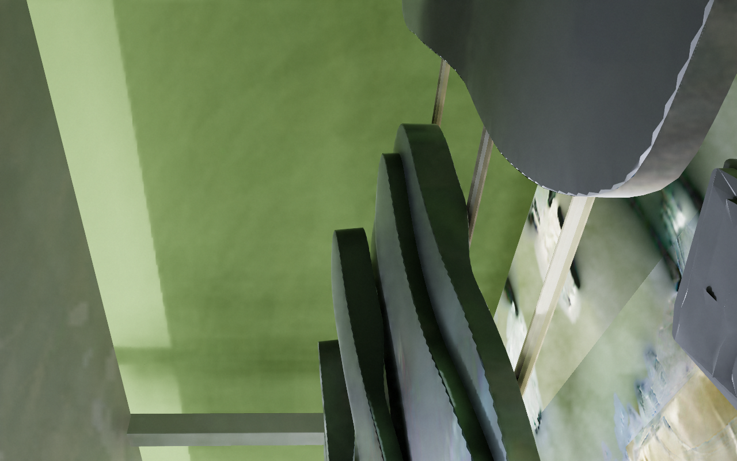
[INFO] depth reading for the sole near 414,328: 244 mm
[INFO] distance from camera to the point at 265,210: 1048 mm
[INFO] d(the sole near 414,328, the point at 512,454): 86 mm
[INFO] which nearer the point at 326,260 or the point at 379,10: the point at 379,10
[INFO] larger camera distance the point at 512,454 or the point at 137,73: the point at 137,73
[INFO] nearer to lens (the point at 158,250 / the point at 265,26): the point at 265,26
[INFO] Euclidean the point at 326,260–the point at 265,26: 421 mm
